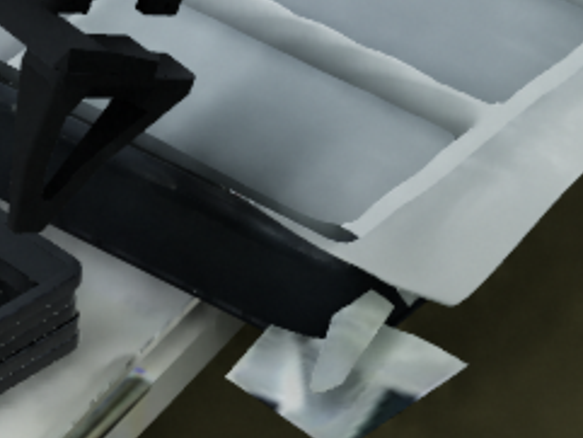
Find the distance between the surface at column 487, row 238 and the camera. Round it.
Answer:
~6 feet
Can you tell how far the surface at column 339, row 168 is from the camera? Round it.
Answer:
~6 feet
How far is the surface at column 151, row 390 from me, looking through this camera? Round it.
Answer:
~6 feet
So how far away from us is the surface at column 15, row 214 in this picture? Round it.
Answer:
~5 feet
How far into the scene is the surface at column 514, row 136, counting from the camera? Round it.
Answer:
~6 feet
Quick one: depth of the surface at column 463, row 238? Round it.
Answer:
~6 feet
